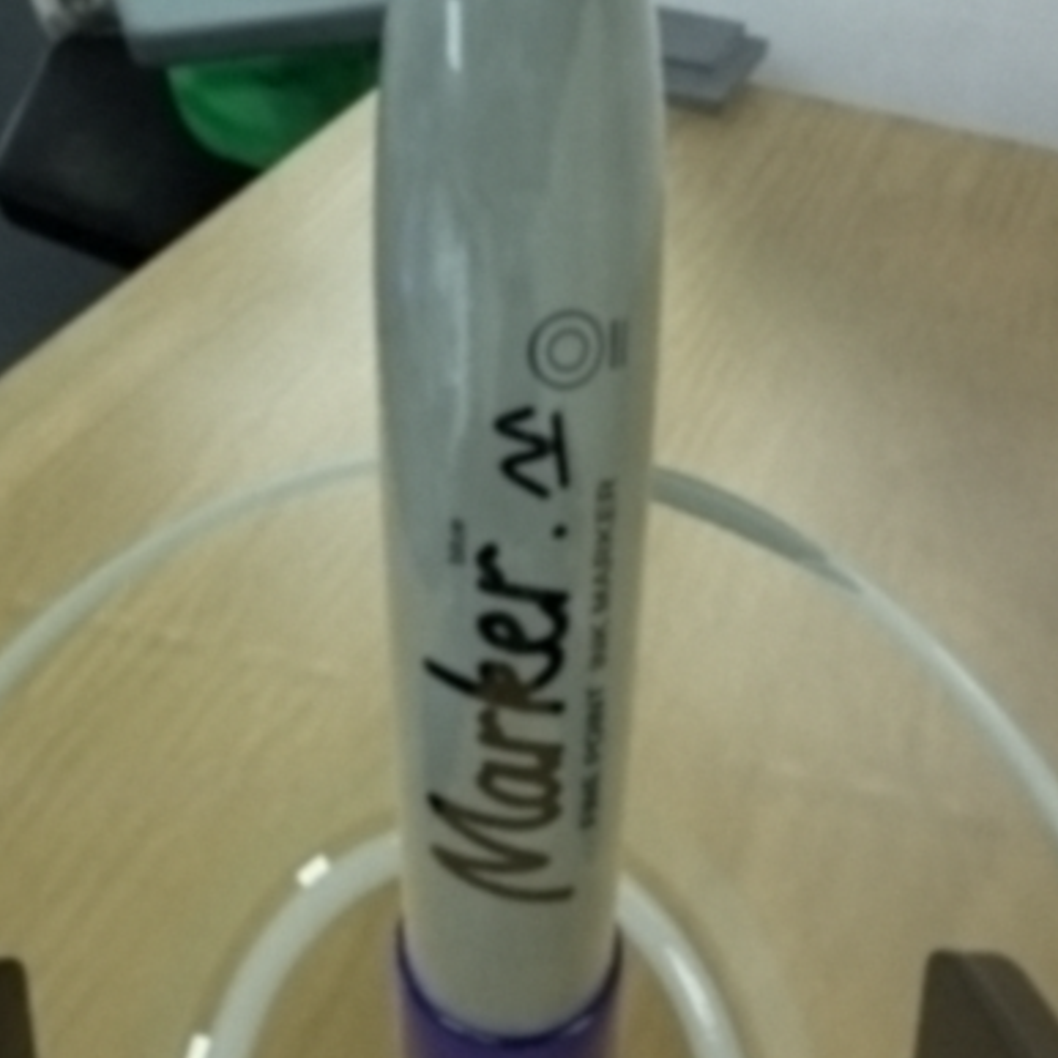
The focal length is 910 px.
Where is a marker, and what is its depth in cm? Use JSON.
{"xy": [564, 452], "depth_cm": 5.8}
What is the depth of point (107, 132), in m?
0.893
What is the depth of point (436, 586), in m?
0.062
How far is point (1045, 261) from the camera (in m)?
0.268
